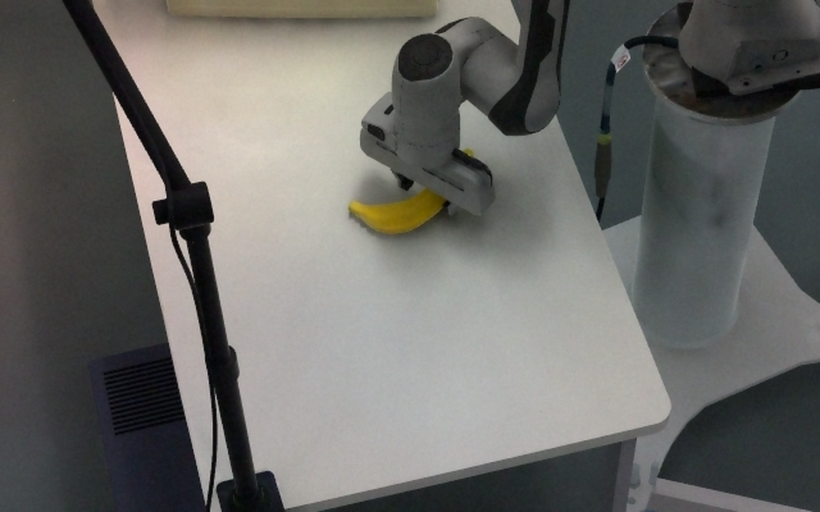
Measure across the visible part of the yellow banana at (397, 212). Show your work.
Physical size: about 11.2 cm
Endpoints: (361, 219), (441, 205)
Size in the image = sqrt((441 - 361)^2 + (219 - 205)^2) = 81 px
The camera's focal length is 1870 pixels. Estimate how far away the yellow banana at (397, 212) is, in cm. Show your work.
Depth = focal length * physical size / size in the image = 1870 * 11.2 / 81 = 258.6 cm
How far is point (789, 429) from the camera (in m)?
3.221
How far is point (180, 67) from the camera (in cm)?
274.1
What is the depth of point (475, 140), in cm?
264.8
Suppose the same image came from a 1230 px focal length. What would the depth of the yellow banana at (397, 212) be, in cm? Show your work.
Depth = focal length * physical size / size in the image = 1230 * 11.2 / 81 = 170.1 cm
